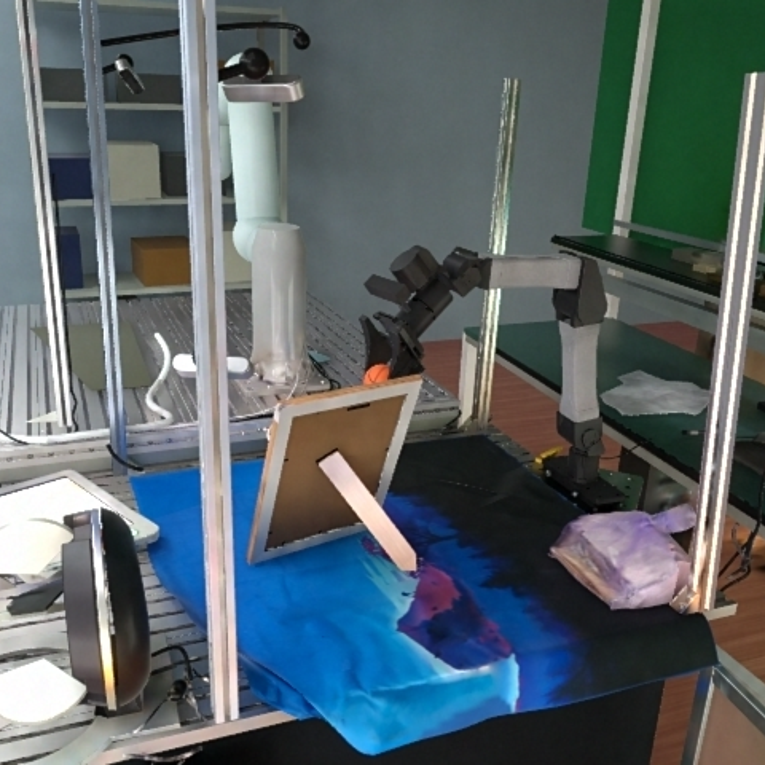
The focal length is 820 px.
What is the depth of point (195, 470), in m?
1.73
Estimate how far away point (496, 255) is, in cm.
144.7
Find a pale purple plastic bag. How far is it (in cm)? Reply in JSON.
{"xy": [641, 549], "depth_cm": 136.7}
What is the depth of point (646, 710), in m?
1.43
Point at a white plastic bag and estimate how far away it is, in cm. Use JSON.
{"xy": [641, 394], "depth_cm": 227.8}
